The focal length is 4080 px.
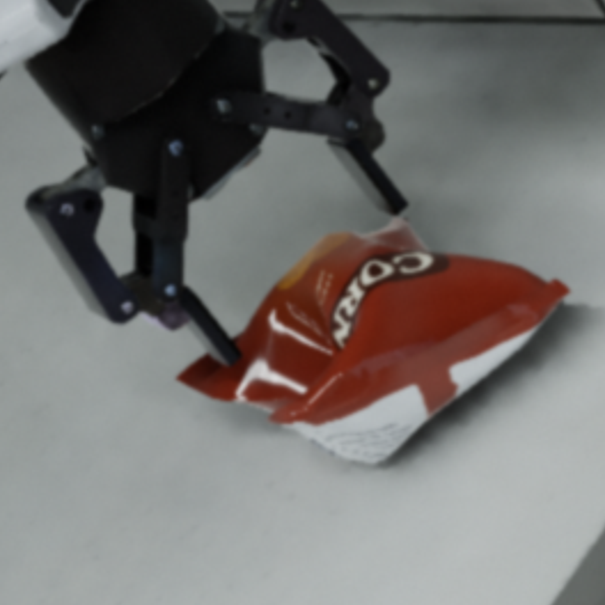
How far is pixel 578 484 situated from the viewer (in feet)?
5.14

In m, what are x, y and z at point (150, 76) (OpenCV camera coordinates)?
(-0.059, -0.087, 1.572)

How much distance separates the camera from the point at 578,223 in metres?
1.70

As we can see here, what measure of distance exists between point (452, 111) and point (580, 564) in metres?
0.35

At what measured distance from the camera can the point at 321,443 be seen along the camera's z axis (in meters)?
1.64

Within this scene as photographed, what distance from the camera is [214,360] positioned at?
1.69 m

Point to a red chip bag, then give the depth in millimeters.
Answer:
(338, 374), 1598 millimeters

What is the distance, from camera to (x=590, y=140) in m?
1.74

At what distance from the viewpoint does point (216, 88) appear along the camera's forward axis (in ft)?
5.28

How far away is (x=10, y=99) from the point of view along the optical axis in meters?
2.06

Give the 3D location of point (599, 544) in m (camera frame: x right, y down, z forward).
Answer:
(0.111, 0.090, 1.526)

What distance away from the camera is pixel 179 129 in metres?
1.61

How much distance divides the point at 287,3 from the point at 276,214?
240mm

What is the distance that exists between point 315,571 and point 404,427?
0.222 ft

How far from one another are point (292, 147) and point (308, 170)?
0.03 m
